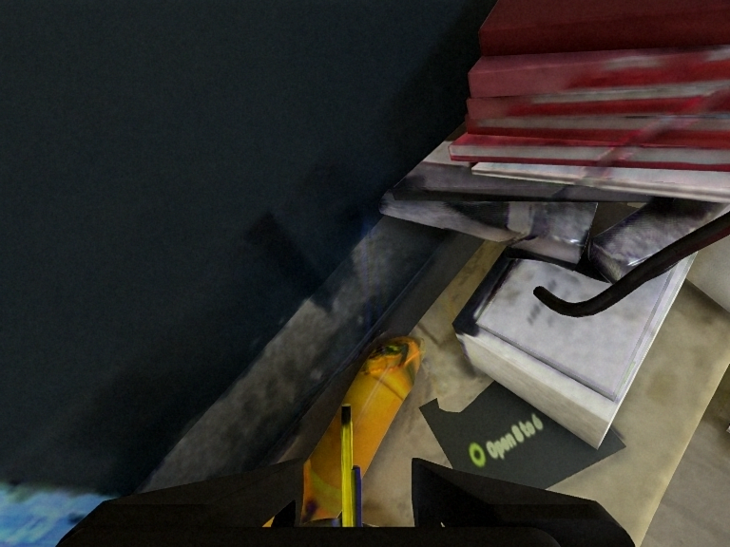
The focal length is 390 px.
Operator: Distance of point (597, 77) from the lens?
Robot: About 12.6 cm
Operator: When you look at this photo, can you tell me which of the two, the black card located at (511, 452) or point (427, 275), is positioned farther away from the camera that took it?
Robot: Point (427, 275)
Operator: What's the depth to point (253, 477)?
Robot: About 8.5 cm
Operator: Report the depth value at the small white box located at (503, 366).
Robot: About 17.4 cm
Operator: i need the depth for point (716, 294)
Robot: About 18.5 cm
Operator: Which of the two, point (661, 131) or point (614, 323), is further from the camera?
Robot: Point (614, 323)
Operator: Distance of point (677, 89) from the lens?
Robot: About 11.9 cm
